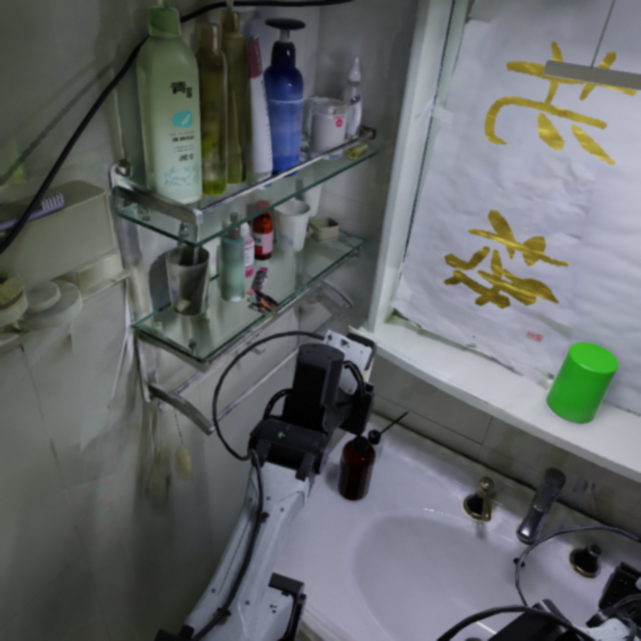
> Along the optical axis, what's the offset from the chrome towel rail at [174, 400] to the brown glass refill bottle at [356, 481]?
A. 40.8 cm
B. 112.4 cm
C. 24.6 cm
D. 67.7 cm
C
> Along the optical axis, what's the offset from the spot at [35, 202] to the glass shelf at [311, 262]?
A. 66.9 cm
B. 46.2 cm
B
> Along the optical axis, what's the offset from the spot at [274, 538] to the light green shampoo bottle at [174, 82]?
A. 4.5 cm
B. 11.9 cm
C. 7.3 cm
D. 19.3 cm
B
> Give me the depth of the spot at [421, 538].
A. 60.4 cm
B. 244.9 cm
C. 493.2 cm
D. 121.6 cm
D
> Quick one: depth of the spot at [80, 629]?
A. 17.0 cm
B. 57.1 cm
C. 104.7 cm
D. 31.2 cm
C
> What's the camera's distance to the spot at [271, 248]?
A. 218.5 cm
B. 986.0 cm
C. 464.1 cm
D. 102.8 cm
D
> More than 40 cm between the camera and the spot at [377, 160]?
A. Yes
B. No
A
